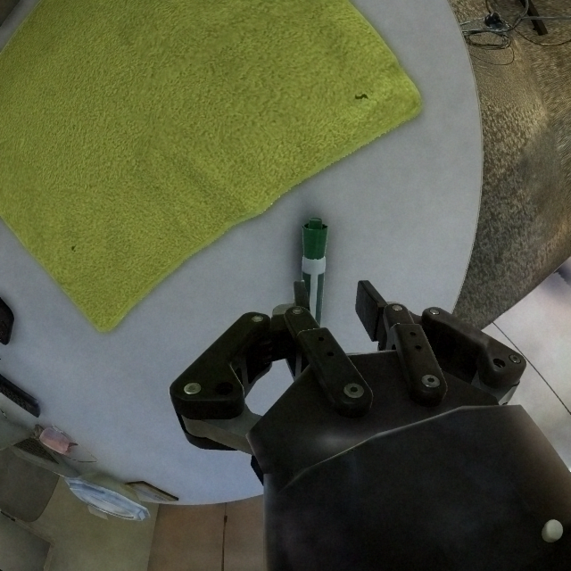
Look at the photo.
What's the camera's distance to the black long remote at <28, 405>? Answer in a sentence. I'd estimate 30.0 cm.
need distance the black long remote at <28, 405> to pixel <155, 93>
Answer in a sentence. That's roughly 50.9 cm.
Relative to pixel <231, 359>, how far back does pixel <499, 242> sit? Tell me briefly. Around 89.7 cm, I think.
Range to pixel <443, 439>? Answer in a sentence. That's 3.5 cm.
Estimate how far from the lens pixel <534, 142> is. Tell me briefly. 76.6 cm from the camera.
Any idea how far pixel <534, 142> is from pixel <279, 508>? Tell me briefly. Around 148.9 cm, point to point.
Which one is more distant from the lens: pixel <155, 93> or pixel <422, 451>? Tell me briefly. Farther: pixel <155, 93>
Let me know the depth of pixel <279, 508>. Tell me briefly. 4.2 cm, roughly.
